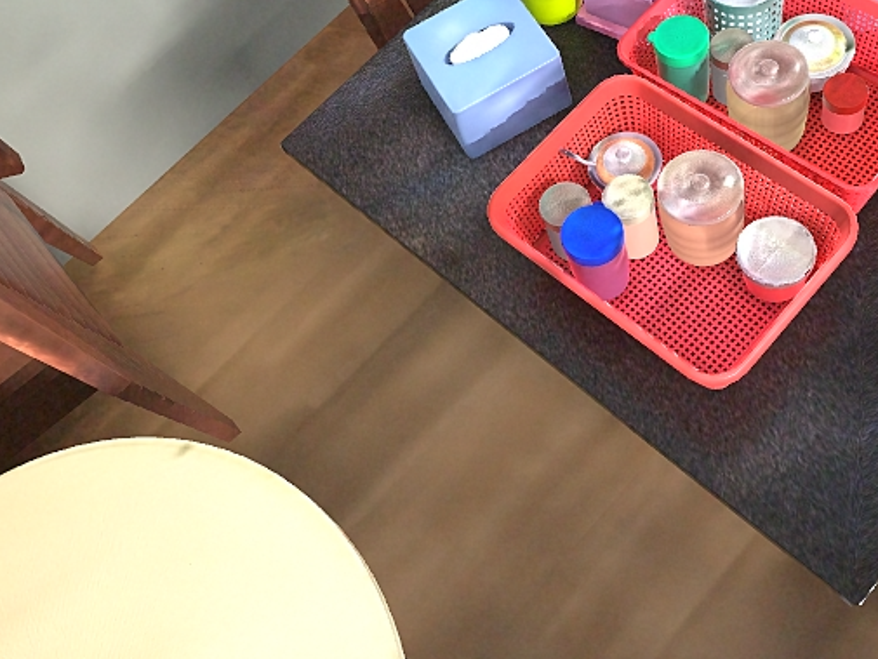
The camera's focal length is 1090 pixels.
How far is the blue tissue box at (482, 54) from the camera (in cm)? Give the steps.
Real size: about 16.1 cm
Opposite edges: (454, 3), (525, 130)
Apparent size = sqrt((525 - 454)^2 + (130 - 3)^2) = 145 px
Distance = focal length * real size / apparent size = 1090 * 16.1 / 145 = 121.0 cm
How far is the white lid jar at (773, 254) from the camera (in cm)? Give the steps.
Real size: about 8.1 cm
Opposite edges: (754, 294), (792, 219)
Apparent size = sqrt((792 - 754)^2 + (294 - 219)^2) = 84 px
Distance = focal length * real size / apparent size = 1090 * 8.1 / 84 = 105.1 cm
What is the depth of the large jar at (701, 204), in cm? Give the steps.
Real size: about 11.7 cm
Opposite edges: (701, 149), (701, 265)
Apparent size = 265 - 149 = 116 px
Distance = focal length * real size / apparent size = 1090 * 11.7 / 116 = 109.9 cm
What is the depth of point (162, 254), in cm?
210.0
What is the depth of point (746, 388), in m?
1.034
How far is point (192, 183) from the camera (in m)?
2.170
